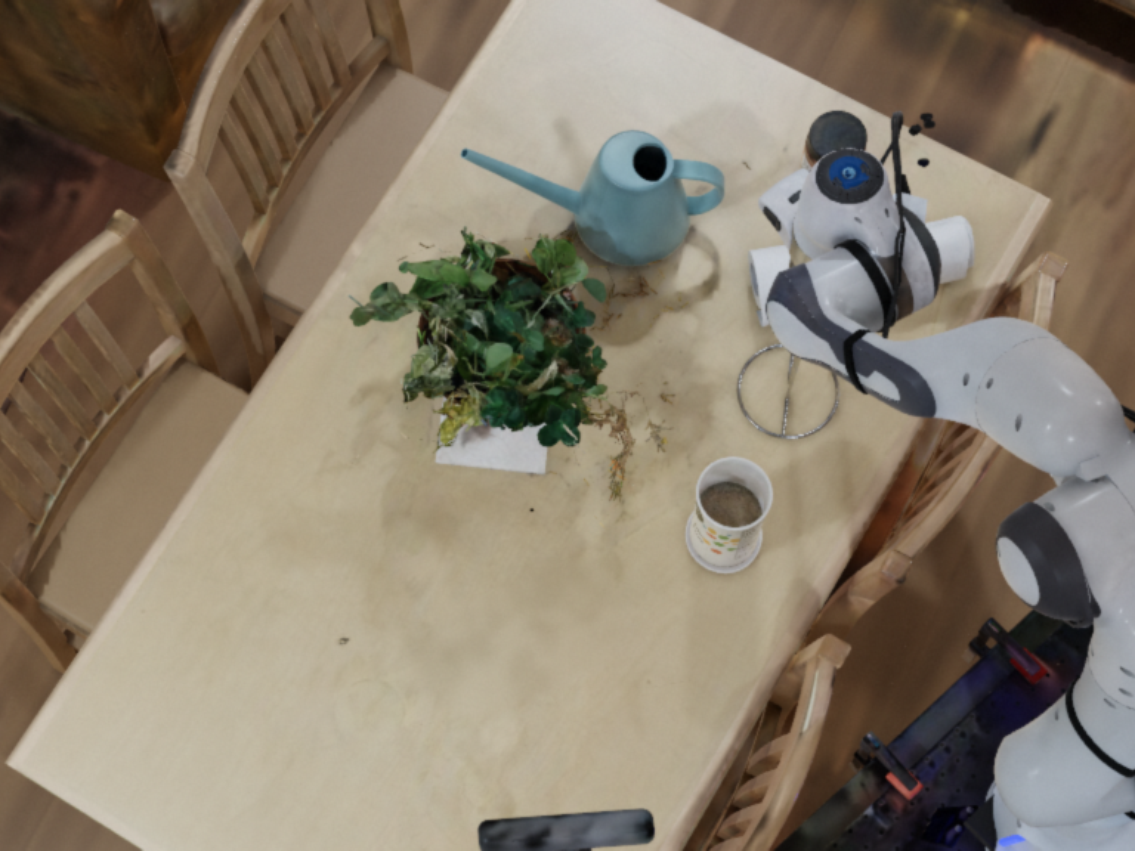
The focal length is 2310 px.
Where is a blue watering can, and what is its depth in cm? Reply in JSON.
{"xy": [634, 217], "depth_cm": 287.2}
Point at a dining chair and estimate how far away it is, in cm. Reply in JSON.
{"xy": [74, 569], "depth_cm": 320.0}
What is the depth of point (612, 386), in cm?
292.5
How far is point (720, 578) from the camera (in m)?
2.836
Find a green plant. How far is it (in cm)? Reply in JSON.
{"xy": [458, 347], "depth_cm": 278.2}
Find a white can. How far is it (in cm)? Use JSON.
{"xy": [723, 528], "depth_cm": 267.1}
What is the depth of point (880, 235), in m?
2.322
